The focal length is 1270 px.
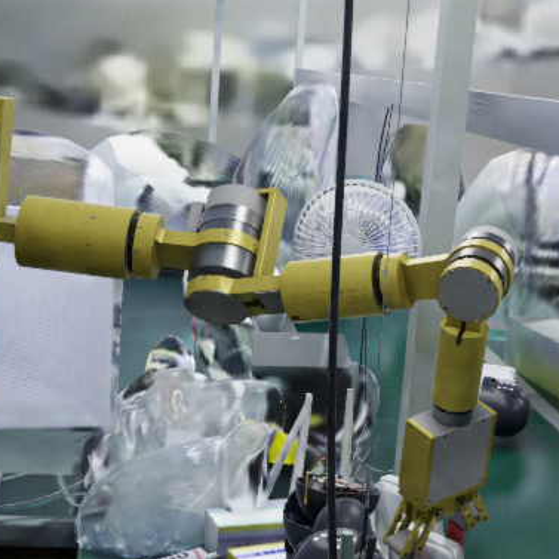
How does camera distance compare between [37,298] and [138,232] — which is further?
[37,298]

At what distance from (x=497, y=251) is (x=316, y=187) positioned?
73.93 inches

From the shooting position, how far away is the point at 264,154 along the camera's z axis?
3.115 meters

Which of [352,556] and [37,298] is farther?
[37,298]

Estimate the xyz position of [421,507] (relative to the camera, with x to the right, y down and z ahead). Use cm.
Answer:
(14.7, 23.6, 131.2)

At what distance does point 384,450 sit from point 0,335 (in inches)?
28.17

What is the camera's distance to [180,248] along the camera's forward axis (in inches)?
55.71

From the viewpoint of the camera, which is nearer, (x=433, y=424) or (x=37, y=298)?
(x=433, y=424)

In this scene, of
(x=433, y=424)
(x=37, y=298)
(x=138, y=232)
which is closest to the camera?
(x=433, y=424)

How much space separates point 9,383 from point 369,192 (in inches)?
26.23

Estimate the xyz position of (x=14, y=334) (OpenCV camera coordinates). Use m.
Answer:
(-0.384, 0.079, 1.850)

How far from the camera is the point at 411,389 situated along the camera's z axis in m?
1.639

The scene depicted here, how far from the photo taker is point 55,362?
1864mm

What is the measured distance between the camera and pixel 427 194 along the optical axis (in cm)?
160.5

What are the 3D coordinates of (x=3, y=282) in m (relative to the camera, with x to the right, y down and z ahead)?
(-0.396, 0.004, 1.836)

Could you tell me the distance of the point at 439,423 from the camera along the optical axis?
129.4cm

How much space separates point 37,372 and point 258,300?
0.594 m

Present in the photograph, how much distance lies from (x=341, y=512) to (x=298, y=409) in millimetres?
557

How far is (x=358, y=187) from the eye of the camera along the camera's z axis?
149.4 centimetres

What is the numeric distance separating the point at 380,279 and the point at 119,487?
0.598 metres

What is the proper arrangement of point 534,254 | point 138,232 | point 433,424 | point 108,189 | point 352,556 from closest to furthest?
point 352,556
point 433,424
point 138,232
point 108,189
point 534,254

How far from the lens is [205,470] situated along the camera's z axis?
171.9cm

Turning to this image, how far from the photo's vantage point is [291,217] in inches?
122.50
